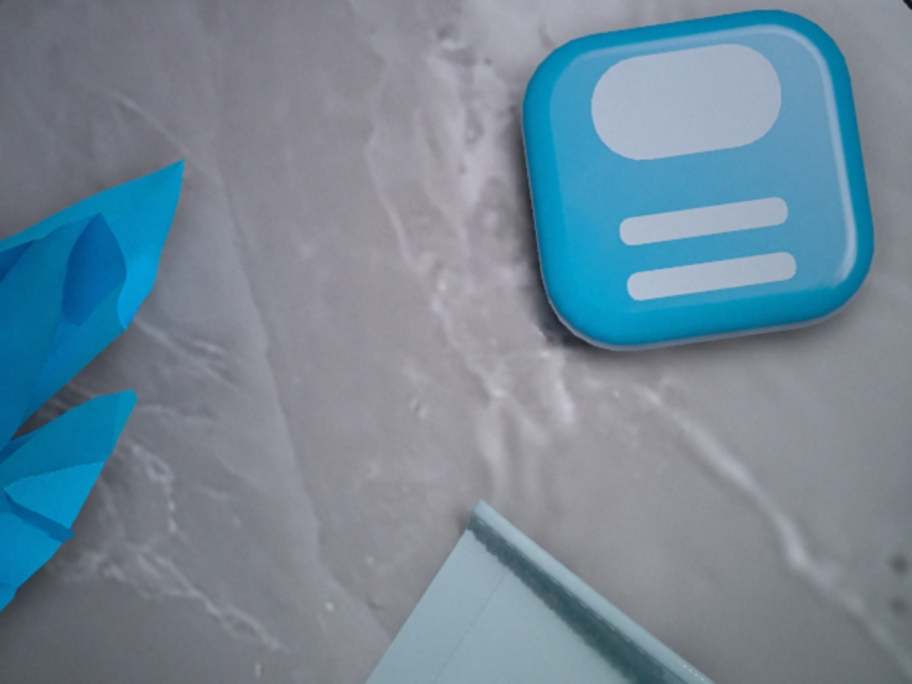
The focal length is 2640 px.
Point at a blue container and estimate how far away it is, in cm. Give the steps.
Position in the image: (680, 220)
Endpoints: (531, 204), (863, 156)
Apparent span = sqrt((863 - 531)**2 + (204 - 156)**2) = 335 px
Physical span ~ 6.0 cm
Distance = focal length * physical span / apparent span = 2640 * 6.0 / 335 = 47.3 cm
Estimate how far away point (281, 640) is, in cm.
48.1
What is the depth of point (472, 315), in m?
0.487
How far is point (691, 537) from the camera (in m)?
0.478
